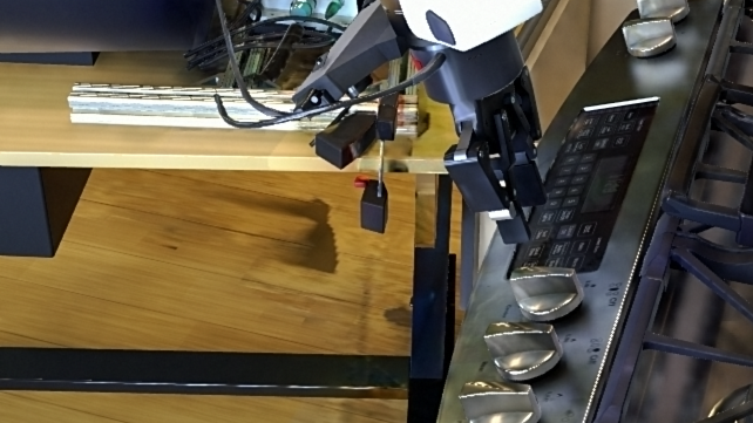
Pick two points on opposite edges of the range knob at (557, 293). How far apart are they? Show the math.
Actual size ~ 5.5 cm
Edges: (515, 297), (582, 292)
Apparent size = sqrt((582 - 515)**2 + (297 - 292)**2) = 67 px
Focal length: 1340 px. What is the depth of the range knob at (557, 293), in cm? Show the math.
Distance from the camera = focal length * actual size / apparent size = 1340 * 5.5 / 67 = 110.0 cm
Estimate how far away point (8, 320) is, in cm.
243.9
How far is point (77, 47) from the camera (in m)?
1.694
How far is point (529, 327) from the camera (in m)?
0.991
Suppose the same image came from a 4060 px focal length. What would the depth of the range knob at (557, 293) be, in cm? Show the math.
Distance from the camera = focal length * actual size / apparent size = 4060 * 5.5 / 67 = 333.3 cm
